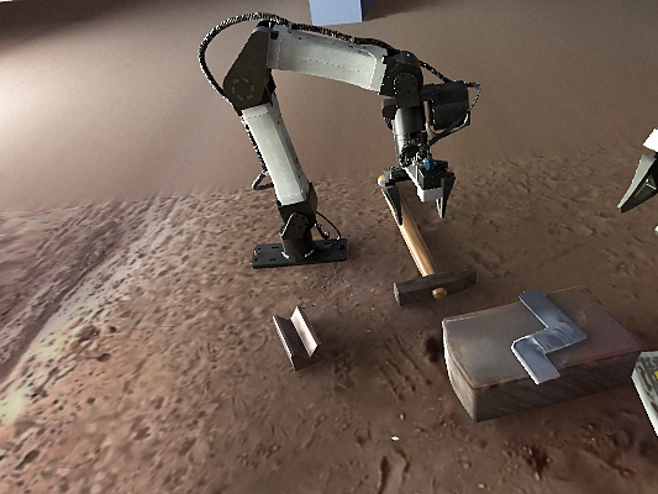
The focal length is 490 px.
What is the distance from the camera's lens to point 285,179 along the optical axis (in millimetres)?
888

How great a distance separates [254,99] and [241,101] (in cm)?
2.2

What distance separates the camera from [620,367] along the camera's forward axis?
2.109 feet

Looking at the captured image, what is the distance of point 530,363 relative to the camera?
0.624 meters

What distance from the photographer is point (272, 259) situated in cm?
101.6

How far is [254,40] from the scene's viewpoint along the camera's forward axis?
71.9 centimetres

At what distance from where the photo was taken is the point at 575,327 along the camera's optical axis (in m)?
0.659

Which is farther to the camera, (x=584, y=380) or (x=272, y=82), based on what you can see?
(x=272, y=82)

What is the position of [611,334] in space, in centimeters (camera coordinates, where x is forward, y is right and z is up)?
(64.7, 38.1, -11.7)

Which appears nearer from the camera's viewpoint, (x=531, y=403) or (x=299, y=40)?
(x=531, y=403)

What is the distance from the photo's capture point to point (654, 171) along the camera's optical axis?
654mm

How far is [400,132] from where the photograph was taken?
0.813 metres

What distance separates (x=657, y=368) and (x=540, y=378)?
0.696 ft

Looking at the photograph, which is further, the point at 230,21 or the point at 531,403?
the point at 230,21

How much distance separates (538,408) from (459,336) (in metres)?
0.145

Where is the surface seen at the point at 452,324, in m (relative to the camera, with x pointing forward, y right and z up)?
(0.699, 0.178, -0.111)

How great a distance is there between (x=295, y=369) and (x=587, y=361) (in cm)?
42.0
